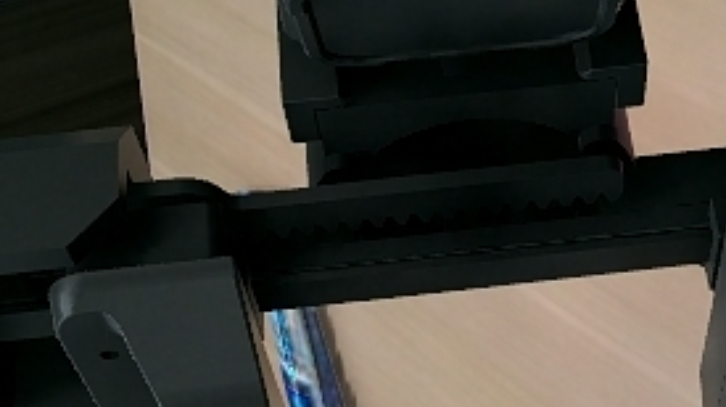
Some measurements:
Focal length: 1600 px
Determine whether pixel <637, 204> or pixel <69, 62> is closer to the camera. Pixel <637, 204> is the nearer one.
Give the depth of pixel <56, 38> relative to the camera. The camera is 159 centimeters from pixel <56, 38>.
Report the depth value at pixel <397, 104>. Roughly 25 centimeters.
